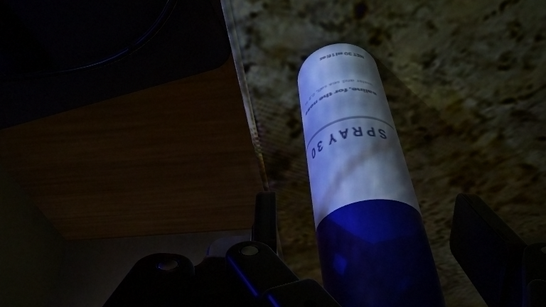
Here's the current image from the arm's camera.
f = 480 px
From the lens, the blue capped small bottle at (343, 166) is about 16.1 cm away.
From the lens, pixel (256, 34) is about 20.3 cm away.
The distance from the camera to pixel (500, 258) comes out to 12.9 cm.
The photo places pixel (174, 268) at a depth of 10.9 cm.
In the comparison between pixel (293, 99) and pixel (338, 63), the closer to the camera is pixel (338, 63).
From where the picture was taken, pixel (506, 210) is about 30.2 cm away.
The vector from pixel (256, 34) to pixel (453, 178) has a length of 14.8 cm.
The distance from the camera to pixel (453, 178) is 27.8 cm.
